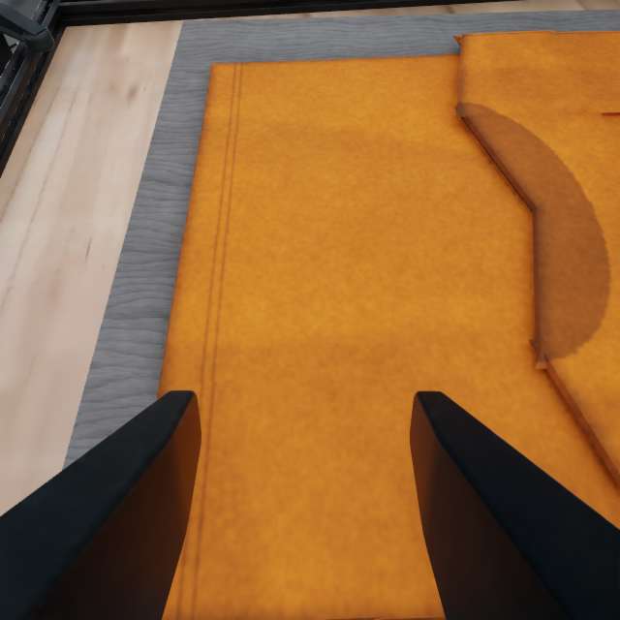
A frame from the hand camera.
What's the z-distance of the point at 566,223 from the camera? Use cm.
Around 20.2 cm
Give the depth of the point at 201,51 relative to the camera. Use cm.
Around 30.6 cm
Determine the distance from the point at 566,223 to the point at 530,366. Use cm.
Around 7.2 cm
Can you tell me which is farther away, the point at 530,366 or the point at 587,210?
The point at 587,210
